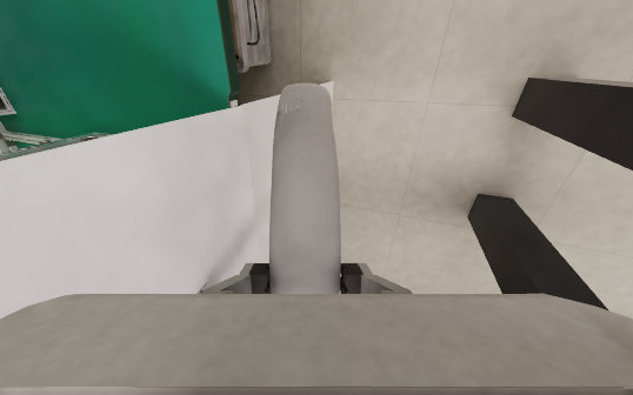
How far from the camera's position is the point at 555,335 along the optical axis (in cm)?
6.9

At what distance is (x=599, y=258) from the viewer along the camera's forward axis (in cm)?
114.9

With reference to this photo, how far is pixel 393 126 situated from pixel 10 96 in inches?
51.99

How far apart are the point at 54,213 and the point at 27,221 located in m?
0.017

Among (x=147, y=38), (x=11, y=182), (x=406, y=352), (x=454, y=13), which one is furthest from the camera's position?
(x=454, y=13)

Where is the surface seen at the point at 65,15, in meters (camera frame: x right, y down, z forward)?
(-0.475, -0.342, 0.394)

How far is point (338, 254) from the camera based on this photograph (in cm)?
12.9

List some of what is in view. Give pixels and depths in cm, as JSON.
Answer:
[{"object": "gray wheel", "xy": [308, 233], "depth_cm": 12.4}, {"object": "gray container", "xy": [252, 9], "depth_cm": 88.3}]

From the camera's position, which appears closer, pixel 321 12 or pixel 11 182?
pixel 11 182

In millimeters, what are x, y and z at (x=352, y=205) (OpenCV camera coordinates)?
(209, 47, 1395)

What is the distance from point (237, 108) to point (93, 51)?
321 mm

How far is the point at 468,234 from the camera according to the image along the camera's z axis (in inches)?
50.18

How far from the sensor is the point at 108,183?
22.2 cm

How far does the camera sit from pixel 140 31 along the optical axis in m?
0.369

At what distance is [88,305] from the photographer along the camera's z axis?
73 mm

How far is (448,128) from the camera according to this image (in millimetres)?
1062

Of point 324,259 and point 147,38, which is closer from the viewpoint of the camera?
point 324,259

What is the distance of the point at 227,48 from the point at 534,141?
1.224 meters
